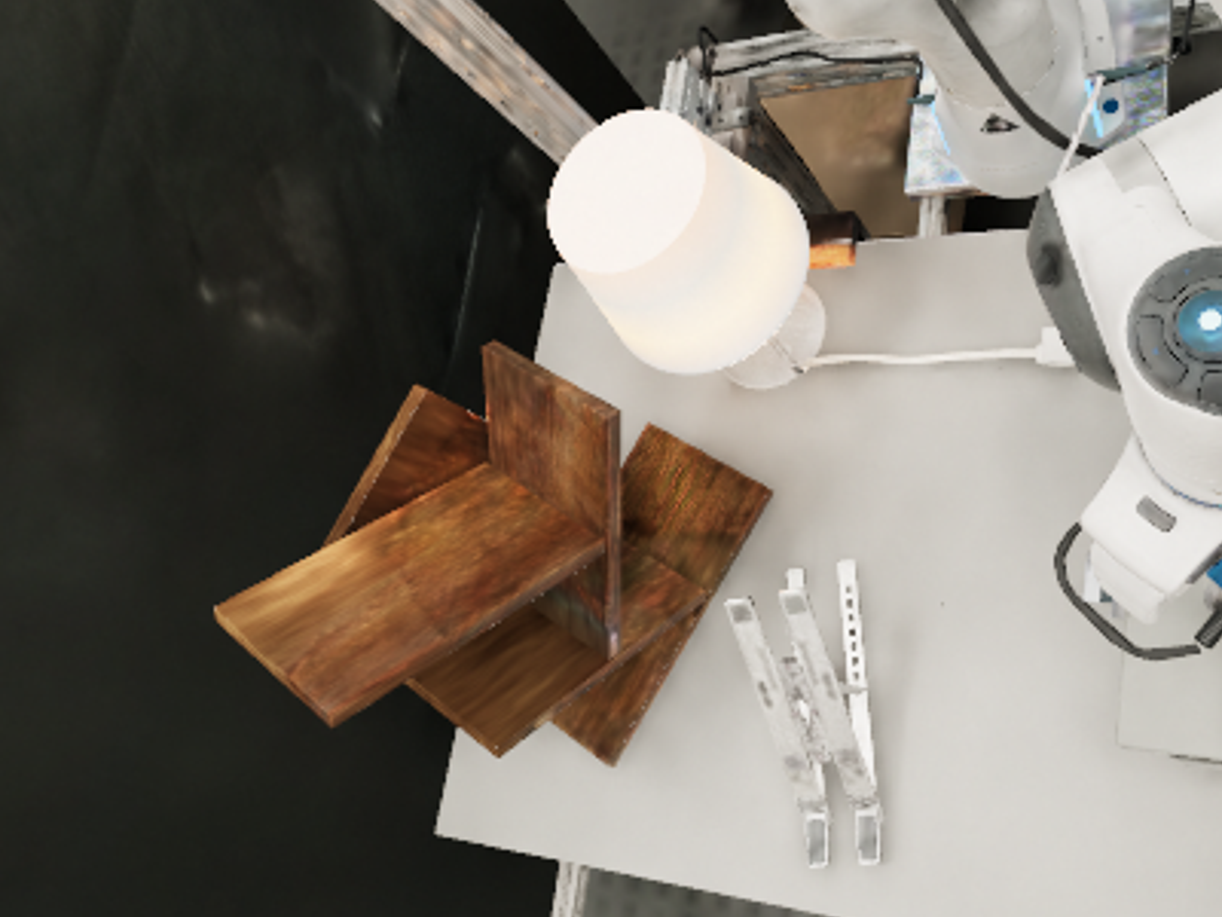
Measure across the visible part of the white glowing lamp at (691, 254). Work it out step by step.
Actual size ≈ 18.3 cm
Endpoints: (604, 317), (784, 189)
Size in the image = √((784 − 604)² + (317 − 189)²) = 221 px
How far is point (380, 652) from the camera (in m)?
0.83
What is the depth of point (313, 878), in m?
1.23
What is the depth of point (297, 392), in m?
1.20
